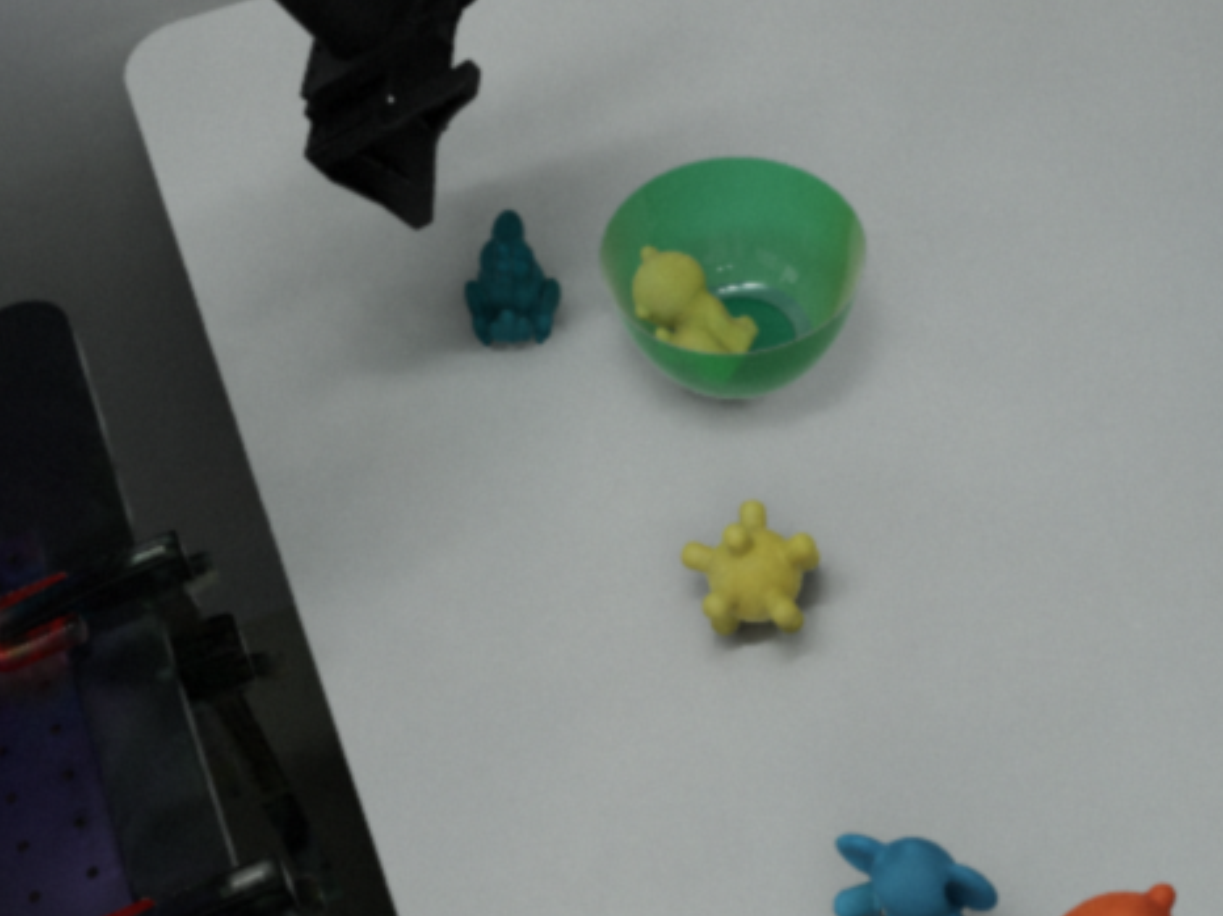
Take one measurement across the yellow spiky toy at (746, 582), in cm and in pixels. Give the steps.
Actual size ≈ 6.7 cm
Endpoints: (705, 613), (810, 537)
Size in pixels = √((810 - 705)² + (613 - 537)²) = 130 px
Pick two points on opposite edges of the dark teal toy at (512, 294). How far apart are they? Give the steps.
Actual size ≈ 7.9 cm
Endpoints: (508, 210), (515, 343)
Size in pixels = √((515 - 508)² + (343 - 210)²) = 133 px
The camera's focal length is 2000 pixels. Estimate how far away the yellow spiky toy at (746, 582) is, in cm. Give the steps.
Distance = focal length × actual size / size in pixels = 2000 × 6.7 / 130 = 103.1 cm
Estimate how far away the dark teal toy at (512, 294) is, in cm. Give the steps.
Distance = focal length × actual size / size in pixels = 2000 × 7.9 / 133 = 118.8 cm
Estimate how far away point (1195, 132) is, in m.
1.295
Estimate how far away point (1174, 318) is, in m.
1.197
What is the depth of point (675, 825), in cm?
100.4
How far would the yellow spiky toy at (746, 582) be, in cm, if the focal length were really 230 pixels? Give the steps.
Distance = focal length × actual size / size in pixels = 230 × 6.7 / 130 = 11.9 cm
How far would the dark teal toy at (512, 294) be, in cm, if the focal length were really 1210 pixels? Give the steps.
Distance = focal length × actual size / size in pixels = 1210 × 7.9 / 133 = 71.9 cm
